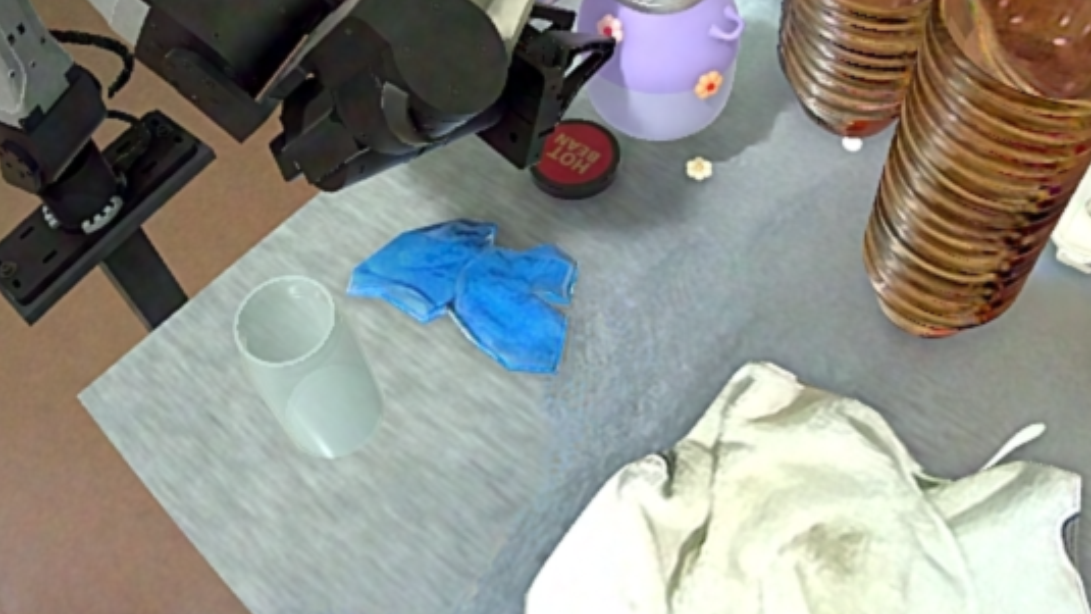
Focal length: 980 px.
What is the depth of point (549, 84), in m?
0.489
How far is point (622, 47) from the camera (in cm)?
57.9
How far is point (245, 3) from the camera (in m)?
0.441
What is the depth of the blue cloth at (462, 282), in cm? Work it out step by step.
Actual span: about 15.1 cm
Opposite edges: (373, 253), (568, 318)
Span in pixels = sqrt((568 - 373)^2 + (318 - 253)^2) = 206 px
Distance = focal length * actual span / span in pixels = 980 * 15.1 / 206 = 71.8 cm
